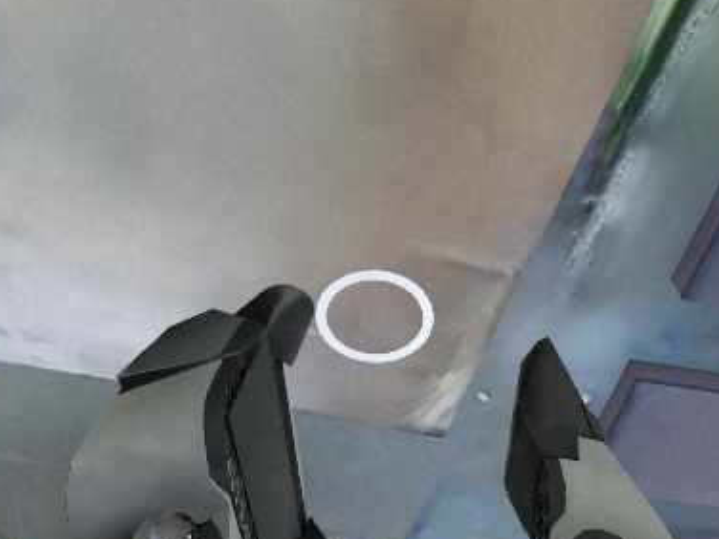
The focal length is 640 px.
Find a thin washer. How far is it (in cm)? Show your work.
Location: (410, 285)
Opposite edges: (315, 316), (431, 316)
Span in pixels = 431 - 315 = 116 px
True span ≈ 2.6 cm
Depth = focal length * true span / span in pixels = 640 * 2.6 / 116 = 14.3 cm
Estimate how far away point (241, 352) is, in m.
0.091
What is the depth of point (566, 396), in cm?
11.5
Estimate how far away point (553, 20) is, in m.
0.108
